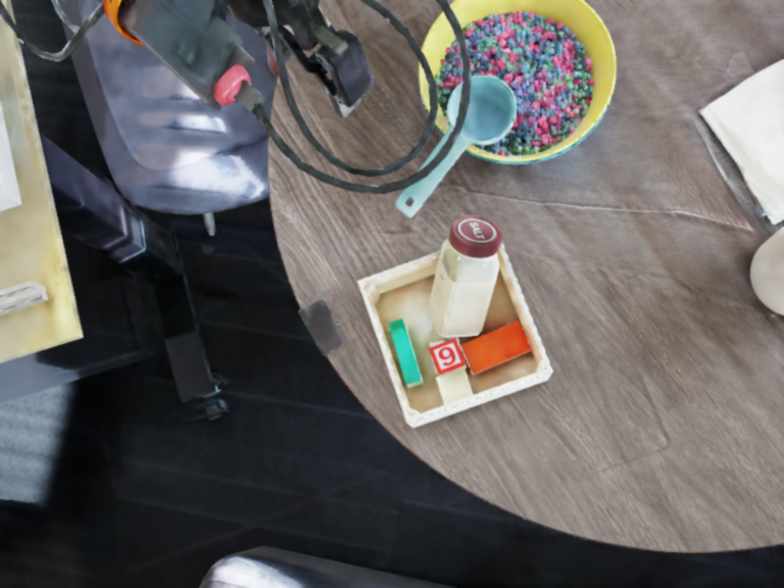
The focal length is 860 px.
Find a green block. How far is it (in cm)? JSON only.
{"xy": [413, 380], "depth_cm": 75.8}
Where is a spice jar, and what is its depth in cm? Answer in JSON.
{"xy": [458, 294], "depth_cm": 72.7}
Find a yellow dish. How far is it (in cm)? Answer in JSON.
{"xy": [463, 11], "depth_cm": 79.7}
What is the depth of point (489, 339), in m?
0.774
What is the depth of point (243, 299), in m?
1.894
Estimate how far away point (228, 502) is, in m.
1.802
